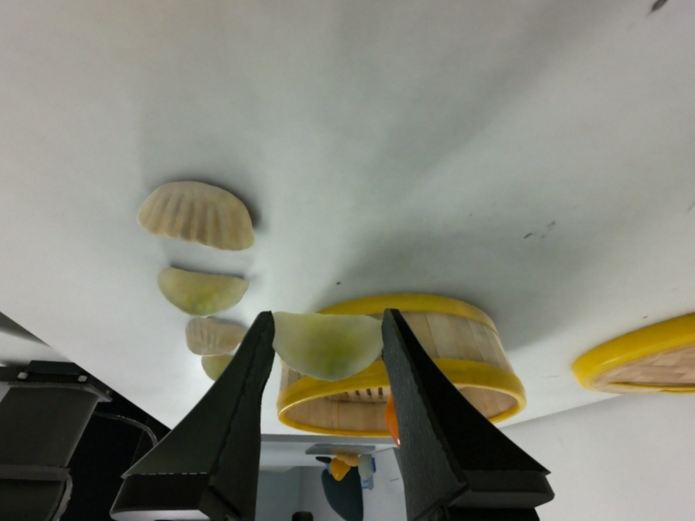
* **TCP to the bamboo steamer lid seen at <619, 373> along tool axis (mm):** 67
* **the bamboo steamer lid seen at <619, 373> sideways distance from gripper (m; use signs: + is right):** 0.312
